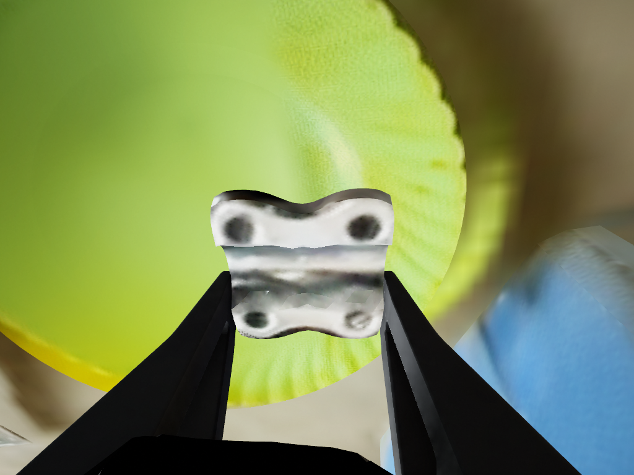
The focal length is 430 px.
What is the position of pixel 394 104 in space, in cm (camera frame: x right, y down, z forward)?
(2.3, -4.0, 13.1)

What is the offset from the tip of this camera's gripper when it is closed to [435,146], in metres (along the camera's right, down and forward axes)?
(0.040, -0.043, 0.003)

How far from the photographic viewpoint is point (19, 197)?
0.138m

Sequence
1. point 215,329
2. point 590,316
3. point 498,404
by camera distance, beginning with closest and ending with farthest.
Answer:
1. point 498,404
2. point 215,329
3. point 590,316

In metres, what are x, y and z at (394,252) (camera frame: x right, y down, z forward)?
(0.028, 0.006, 0.159)

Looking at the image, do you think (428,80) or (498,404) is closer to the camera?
(498,404)

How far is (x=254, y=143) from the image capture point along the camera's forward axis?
0.146 meters

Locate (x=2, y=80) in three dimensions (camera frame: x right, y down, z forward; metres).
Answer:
(-0.087, -0.043, 0.119)

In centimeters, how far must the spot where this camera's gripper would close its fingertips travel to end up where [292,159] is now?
4.4

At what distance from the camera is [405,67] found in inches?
4.91

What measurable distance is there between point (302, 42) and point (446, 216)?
73 millimetres

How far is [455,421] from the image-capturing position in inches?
2.98

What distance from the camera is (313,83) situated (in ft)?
0.424

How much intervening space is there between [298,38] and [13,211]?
106mm

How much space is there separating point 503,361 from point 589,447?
50 millimetres

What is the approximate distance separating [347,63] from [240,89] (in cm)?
3.5

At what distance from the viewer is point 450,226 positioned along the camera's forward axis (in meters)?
0.151

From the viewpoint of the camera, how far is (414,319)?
4.12 inches

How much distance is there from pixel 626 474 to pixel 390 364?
6.3 cm

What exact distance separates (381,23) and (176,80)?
0.064 metres

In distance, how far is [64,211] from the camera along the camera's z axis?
0.488 feet

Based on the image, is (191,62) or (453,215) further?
(453,215)

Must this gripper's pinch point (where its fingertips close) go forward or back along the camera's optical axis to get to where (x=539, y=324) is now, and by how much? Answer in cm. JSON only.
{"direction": "forward", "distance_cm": 2.3}

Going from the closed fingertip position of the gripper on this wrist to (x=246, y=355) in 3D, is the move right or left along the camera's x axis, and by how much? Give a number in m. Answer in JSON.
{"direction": "left", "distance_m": 0.026}

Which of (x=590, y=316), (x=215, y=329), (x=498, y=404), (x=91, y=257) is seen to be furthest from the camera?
(x=91, y=257)

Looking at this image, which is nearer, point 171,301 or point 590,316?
point 590,316

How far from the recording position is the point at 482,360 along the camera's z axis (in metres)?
0.182
